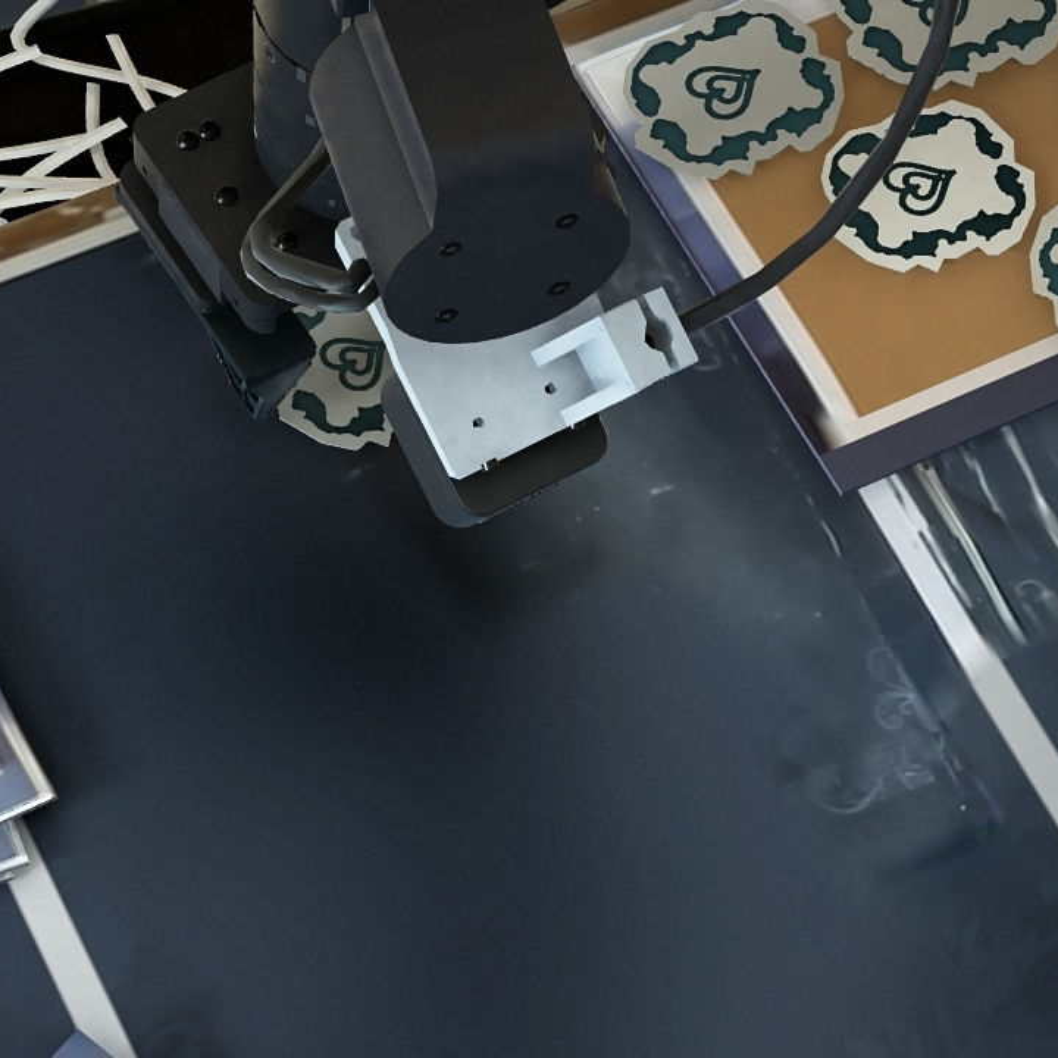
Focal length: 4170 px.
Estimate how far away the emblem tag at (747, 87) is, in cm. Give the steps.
Real size ≈ 6.1 cm
Edges: (636, 117), (840, 63)
Size in pixels = √((840 - 636)² + (117 - 63)²) = 211 px
Distance = focal length × real size / size in pixels = 4170 × 6.1 / 211 = 120.6 cm
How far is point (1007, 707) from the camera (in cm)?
107.4
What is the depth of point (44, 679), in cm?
107.9
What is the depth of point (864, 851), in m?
1.054
